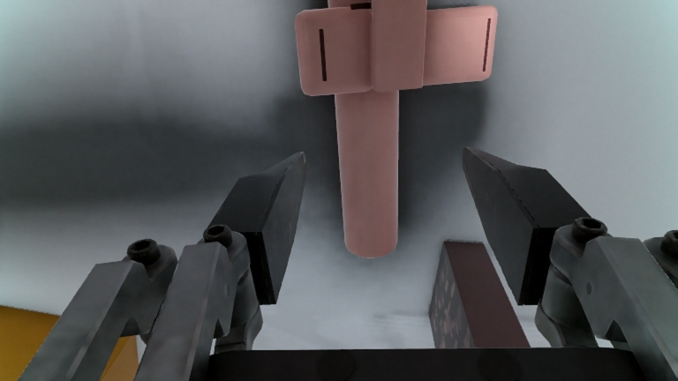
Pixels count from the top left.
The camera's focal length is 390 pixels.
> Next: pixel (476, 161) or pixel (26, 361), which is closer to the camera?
pixel (476, 161)
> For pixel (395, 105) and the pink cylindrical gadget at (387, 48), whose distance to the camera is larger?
pixel (395, 105)
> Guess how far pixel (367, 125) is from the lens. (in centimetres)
15.8
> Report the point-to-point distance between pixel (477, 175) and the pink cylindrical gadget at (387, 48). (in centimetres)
5.4
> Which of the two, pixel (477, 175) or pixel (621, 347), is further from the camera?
pixel (477, 175)
